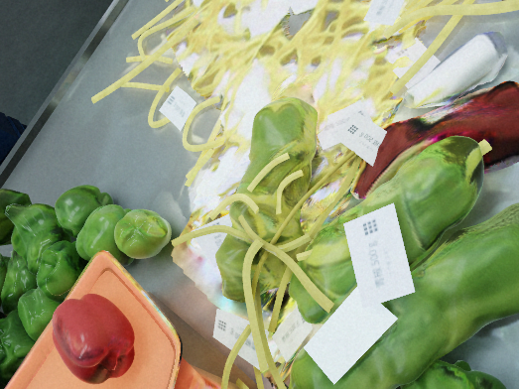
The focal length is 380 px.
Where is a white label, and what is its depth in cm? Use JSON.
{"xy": [369, 134], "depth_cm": 44.7}
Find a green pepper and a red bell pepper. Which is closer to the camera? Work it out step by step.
Green pepper: at (151, 227), depth ≈ 51.0 cm
Red bell pepper: at (78, 325), depth ≈ 35.9 cm
Depths: 35.9 < 51.0
Answer: red bell pepper
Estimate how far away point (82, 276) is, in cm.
45.2
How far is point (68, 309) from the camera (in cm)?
37.8
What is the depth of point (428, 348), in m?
0.311
